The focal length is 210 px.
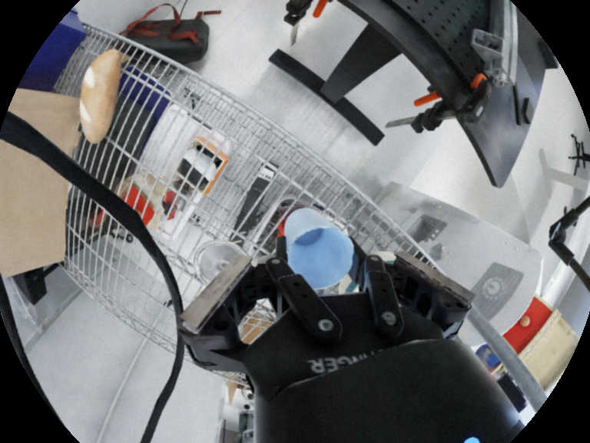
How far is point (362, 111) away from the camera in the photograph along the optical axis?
88.6 centimetres

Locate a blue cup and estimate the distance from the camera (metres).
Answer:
(306,236), 0.204 metres

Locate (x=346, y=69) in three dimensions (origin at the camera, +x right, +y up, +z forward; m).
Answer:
(0.138, 0.410, 0.461)

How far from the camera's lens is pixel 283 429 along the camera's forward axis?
30mm

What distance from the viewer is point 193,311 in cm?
7.0

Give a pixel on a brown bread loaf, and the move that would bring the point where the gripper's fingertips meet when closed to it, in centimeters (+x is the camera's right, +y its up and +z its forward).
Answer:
(104, 105), offset (-27.2, 17.6, 0.1)

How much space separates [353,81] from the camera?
49.4cm

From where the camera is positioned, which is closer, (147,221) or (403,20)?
(403,20)

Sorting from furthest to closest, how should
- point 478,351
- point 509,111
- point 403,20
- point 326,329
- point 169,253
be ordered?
point 169,253 > point 478,351 > point 509,111 > point 403,20 > point 326,329

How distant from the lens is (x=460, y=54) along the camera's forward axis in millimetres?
160

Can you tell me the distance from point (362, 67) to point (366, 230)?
65.4 cm

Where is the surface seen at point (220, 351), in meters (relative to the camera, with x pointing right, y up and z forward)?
(-0.028, -0.050, 0.067)

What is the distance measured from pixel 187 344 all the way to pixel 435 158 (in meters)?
1.300

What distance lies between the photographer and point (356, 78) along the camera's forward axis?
0.470 m

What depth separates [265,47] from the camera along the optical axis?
753 millimetres

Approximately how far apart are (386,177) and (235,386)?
4.876ft

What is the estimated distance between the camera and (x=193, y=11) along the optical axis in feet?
2.049

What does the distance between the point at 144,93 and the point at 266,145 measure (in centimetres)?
58.2

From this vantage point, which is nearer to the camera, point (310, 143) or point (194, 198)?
point (194, 198)
